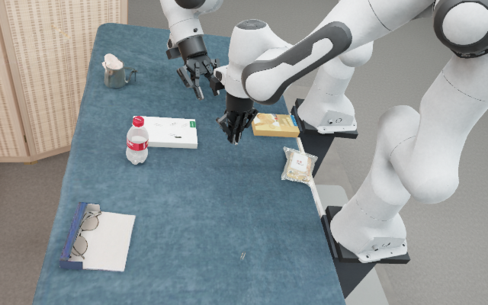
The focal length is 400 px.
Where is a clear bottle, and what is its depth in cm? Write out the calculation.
Pixel: (137, 149)
Edges: (126, 143), (147, 144)
Apparent span = √((147 - 126)² + (144 - 143)²) = 21 px
True span ≈ 5.7 cm
Depth = focal length · true span / apparent span = 400 · 5.7 / 21 = 108.6 cm
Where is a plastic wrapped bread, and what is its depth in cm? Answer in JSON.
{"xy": [304, 163], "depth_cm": 126.8}
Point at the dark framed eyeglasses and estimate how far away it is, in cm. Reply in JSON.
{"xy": [81, 248], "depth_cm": 94.3}
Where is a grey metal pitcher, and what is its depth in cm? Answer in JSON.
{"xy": [117, 79], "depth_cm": 135.0}
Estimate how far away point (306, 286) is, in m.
1.01
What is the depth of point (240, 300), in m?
0.94
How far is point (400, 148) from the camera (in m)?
0.87
